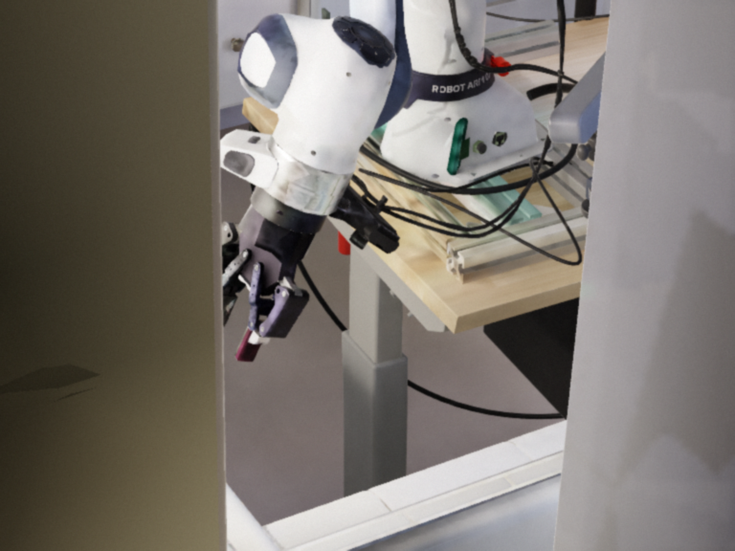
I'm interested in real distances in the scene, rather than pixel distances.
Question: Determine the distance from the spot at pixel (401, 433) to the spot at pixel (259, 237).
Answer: Around 0.86 meters, point to point.

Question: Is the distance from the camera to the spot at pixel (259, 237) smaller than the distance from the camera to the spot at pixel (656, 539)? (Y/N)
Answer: N.

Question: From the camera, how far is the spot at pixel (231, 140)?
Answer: About 1.90 meters from the camera.

